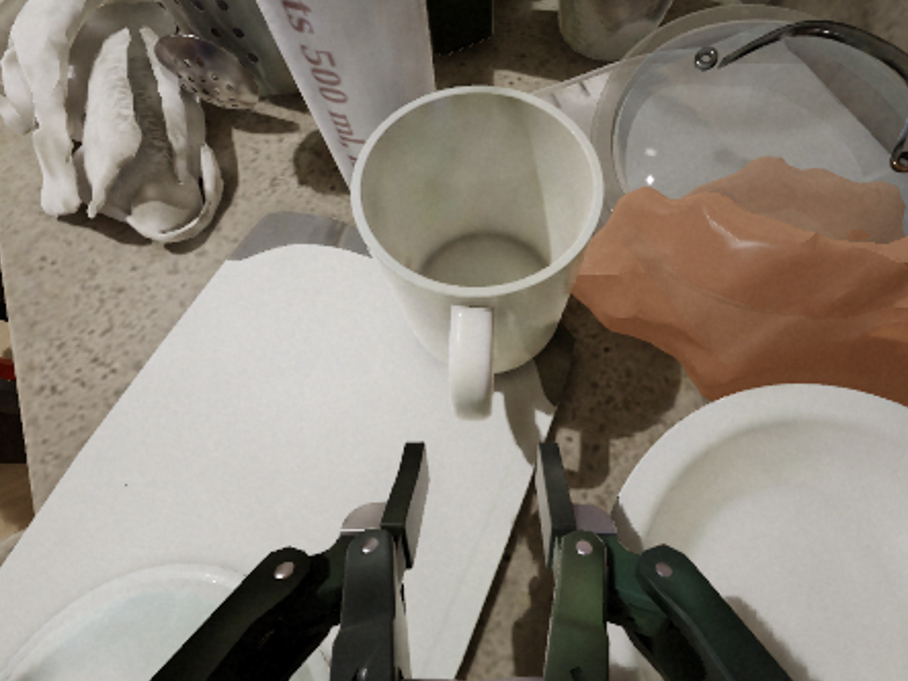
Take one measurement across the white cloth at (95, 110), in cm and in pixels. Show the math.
True size ≈ 12.5 cm
Edges: (16, 132), (182, 87)
Size in the image = sqrt((182 - 16)^2 + (132 - 87)^2) = 172 px
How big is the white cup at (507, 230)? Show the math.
True size ≈ 8.8 cm
Edges: (391, 290), (604, 181)
Size in the image = sqrt((604 - 391)^2 + (290 - 181)^2) = 239 px
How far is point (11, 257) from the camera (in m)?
0.250
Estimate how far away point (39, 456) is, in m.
0.216
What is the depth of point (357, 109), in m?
0.179
